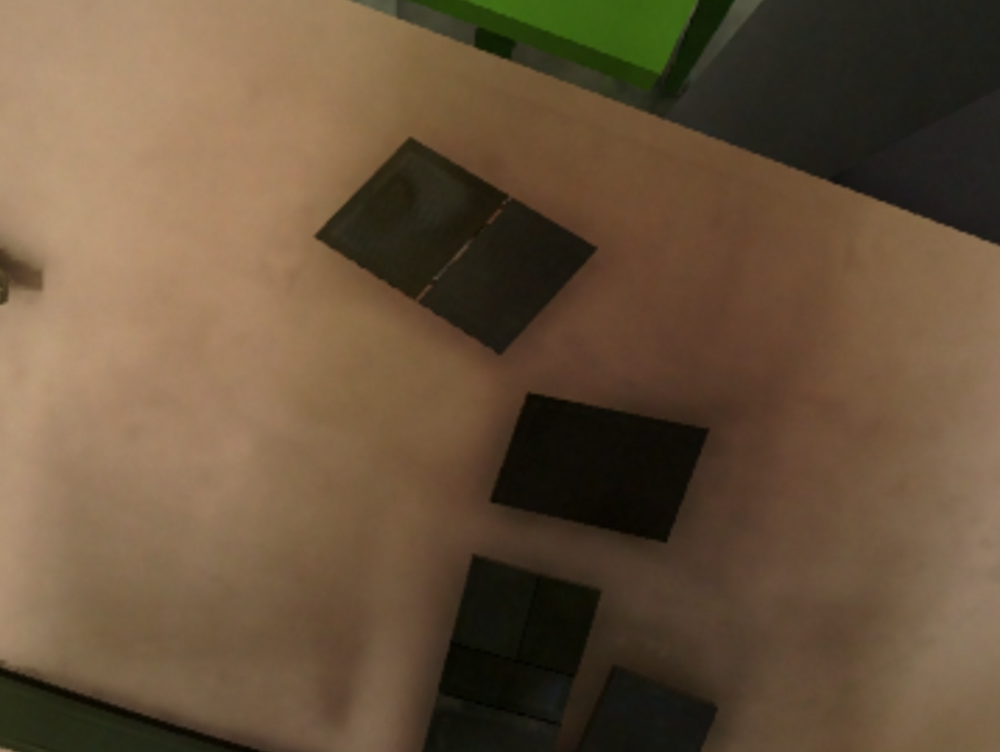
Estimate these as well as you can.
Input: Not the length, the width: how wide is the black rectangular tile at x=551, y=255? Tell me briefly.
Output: Best guess: 0.8 inches.
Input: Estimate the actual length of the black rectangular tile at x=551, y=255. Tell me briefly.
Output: I make the black rectangular tile at x=551, y=255 about 1.1 inches.
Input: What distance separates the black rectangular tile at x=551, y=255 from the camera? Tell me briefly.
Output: About 3.9 inches.
